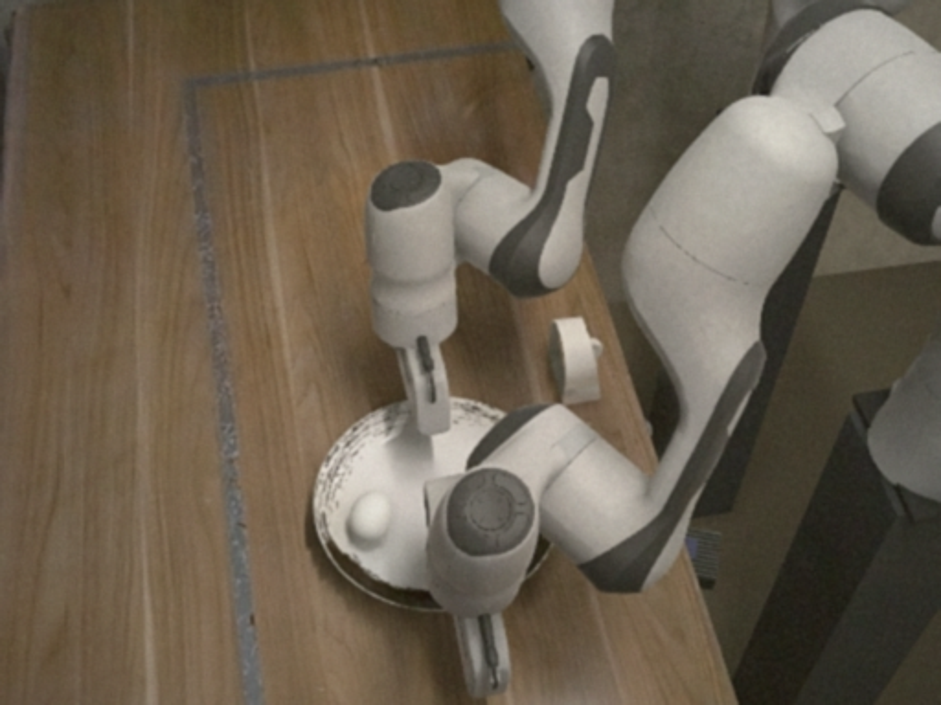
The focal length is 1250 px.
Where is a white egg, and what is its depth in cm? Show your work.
Location: (372, 514)
Edge pixels: (370, 490), (370, 541)
Apparent size = 541 - 490 = 51 px
True size ~ 5.3 cm
Distance = focal length * true size / apparent size = 1250 * 5.3 / 51 = 129.9 cm
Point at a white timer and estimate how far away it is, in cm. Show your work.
Location: (581, 384)
Edge pixels: (575, 318), (575, 403)
Apparent size = 403 - 318 = 85 px
True size ~ 10.1 cm
Distance = focal length * true size / apparent size = 1250 * 10.1 / 85 = 148.5 cm
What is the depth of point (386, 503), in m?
1.27
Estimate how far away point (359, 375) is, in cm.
145.9
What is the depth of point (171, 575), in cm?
129.6
